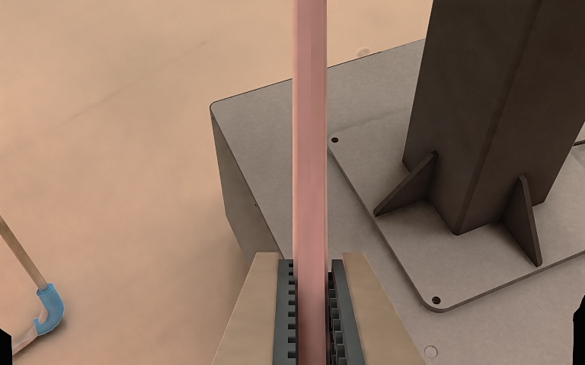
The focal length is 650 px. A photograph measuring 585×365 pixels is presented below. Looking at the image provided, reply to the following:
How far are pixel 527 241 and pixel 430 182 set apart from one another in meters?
0.116

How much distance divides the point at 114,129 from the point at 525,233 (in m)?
0.797

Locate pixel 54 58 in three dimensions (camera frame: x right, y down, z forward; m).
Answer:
(-0.488, -0.254, 1.323)

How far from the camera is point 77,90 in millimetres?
1267

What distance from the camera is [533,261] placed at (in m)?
0.668

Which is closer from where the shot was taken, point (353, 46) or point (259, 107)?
point (259, 107)

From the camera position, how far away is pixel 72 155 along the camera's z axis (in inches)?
45.77

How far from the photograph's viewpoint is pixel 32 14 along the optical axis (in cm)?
141.5

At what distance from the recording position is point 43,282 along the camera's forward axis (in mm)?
915

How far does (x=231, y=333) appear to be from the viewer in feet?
0.292

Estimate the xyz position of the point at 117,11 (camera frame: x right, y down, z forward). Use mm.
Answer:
(-384, -375, 1417)

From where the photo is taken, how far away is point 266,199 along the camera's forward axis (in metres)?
0.736

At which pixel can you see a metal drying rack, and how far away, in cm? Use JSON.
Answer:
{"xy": [43, 325], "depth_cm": 93.4}

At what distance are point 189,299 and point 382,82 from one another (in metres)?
0.435

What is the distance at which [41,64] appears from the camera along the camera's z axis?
1314 millimetres

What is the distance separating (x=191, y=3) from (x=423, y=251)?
3.147 ft

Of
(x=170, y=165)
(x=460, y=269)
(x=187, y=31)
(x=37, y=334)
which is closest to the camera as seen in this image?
(x=460, y=269)

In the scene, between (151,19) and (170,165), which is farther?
(151,19)
